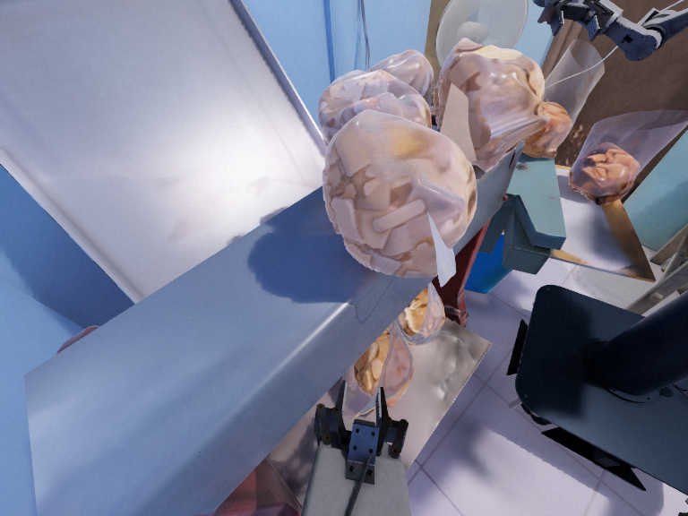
Input: Between the spot at pixel (310, 444) and the spot at pixel (494, 148), what's closest to the camera?
Output: the spot at pixel (494, 148)
Input: The big snack bag at pixel (494, 77) from the spot at pixel (471, 289), distance in centimetres?
Output: around 125.9 centimeters
Input: distance from camera to the big snack bag at pixel (494, 77) in centimetres?
Output: around 25.0 centimeters
Input: Which has the larger distance to the camera, the spot at pixel (235, 403) or the spot at pixel (415, 432)?
Output: the spot at pixel (415, 432)
Input: Could you check if the spot at pixel (352, 319) is closer to the camera than 30 centimeters? Write 1 for yes and 0 for no.
Output: 1
Input: Distance from camera: which is greater, the spot at pixel (179, 189) or the spot at pixel (471, 289)?
Output: the spot at pixel (471, 289)
